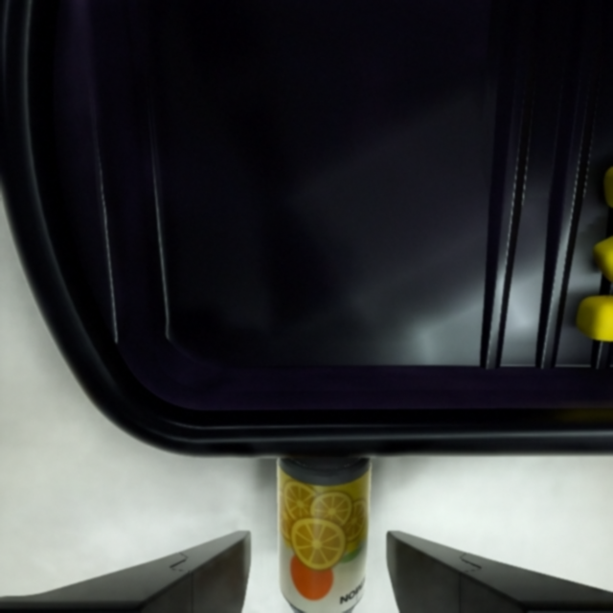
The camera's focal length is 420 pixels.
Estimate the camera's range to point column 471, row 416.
11.1 cm
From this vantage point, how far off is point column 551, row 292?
12.8 cm
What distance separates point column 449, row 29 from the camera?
11.4 cm
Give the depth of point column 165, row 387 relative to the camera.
11.6 cm
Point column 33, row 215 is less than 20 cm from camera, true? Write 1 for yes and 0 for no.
1
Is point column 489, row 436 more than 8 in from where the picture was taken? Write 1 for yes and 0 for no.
0
